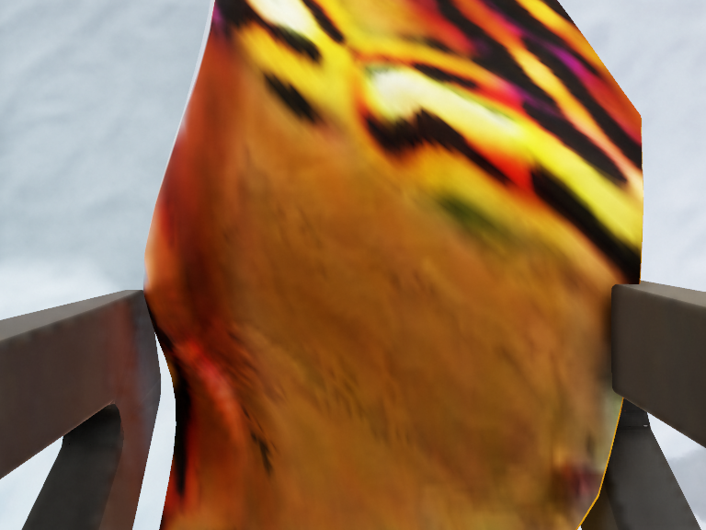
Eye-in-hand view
(1) Need depth of the spot at (243, 474) from the camera.
Solution: about 7.8 cm
(2) If you measured straight from the spot at (630, 341) to the spot at (232, 238) with a ruler, what would you get?
Solution: about 3.6 cm
(3) Could you work out the distance between the spot at (682, 35) and the spot at (174, 409)?
Solution: about 13.8 cm
(4) The spot at (243, 474) is how far from the spot at (489, 293)?
Solution: about 3.4 cm
(5) What is the distance between the camera and the spot at (174, 409)?
Solution: about 14.9 cm
(6) Please compare the spot at (682, 35) and the spot at (232, 238) and say which is nearer to the camera.
Solution: the spot at (232, 238)
(7) How far is the spot at (630, 341) from me, looking through this camera?
Solution: about 6.1 cm
